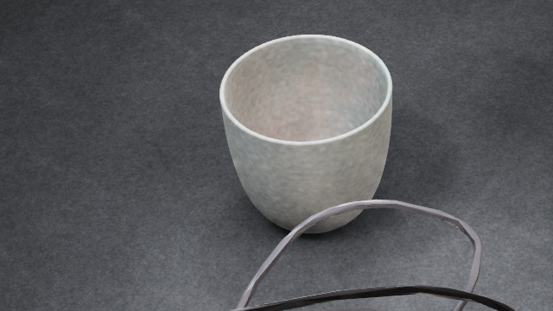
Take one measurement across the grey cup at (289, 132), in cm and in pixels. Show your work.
True size ≈ 10.3 cm
Edges: (230, 152), (392, 98)
Size in the image = √((392 − 230)² + (152 − 98)²) = 171 px
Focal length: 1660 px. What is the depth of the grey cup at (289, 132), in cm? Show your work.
Distance from the camera = focal length × true size ÷ size in the image = 1660 × 10.3 ÷ 171 = 100.0 cm
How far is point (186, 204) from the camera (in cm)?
108.4
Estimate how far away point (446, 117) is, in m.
1.13
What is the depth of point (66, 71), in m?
1.20
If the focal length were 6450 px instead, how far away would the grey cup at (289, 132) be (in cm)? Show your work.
Distance from the camera = focal length × true size ÷ size in the image = 6450 × 10.3 ÷ 171 = 388.5 cm
